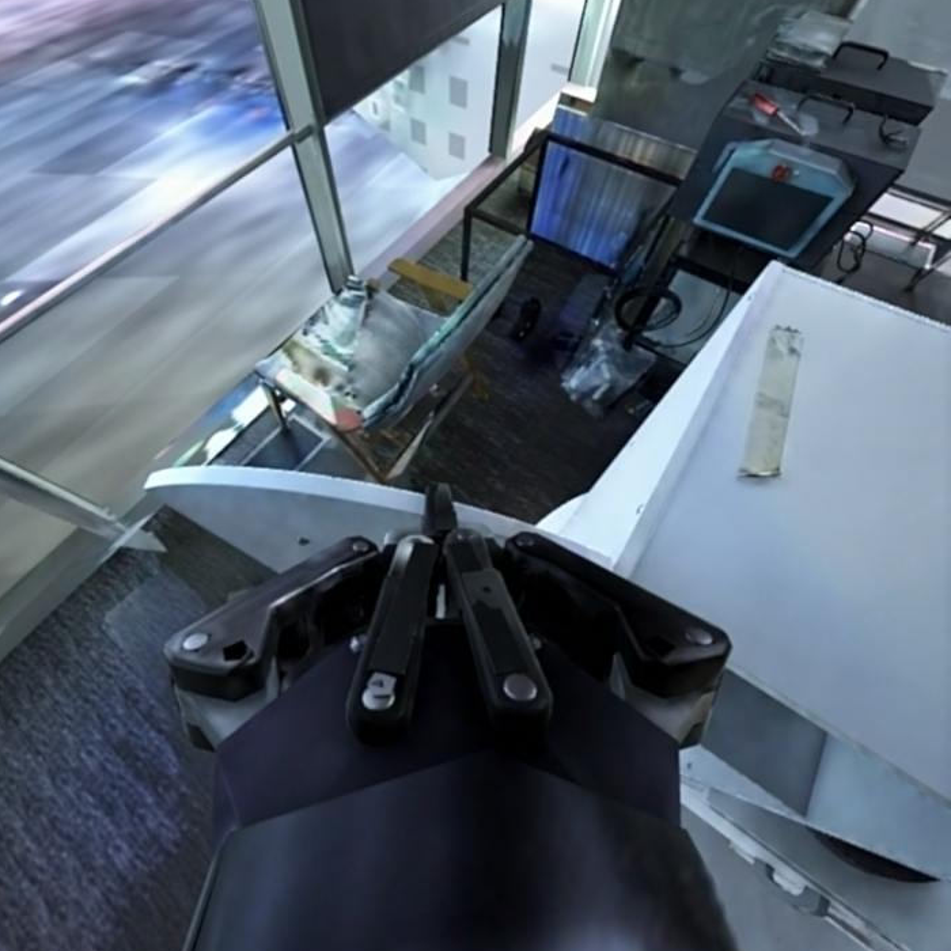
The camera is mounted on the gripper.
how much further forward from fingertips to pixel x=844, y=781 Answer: 2.4 in.
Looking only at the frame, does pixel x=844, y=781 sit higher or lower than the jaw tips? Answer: Lower.
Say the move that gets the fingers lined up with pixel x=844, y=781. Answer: 12.2 in to the right, then 10.6 in down.
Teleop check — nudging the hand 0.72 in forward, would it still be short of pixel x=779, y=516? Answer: Yes.
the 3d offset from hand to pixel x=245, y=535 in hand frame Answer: 5.1 in to the left, then 3.0 in down, then 3.9 in forward.
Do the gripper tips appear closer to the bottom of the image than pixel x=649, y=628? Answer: No.
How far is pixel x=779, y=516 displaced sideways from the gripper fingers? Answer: 7.1 in to the right.
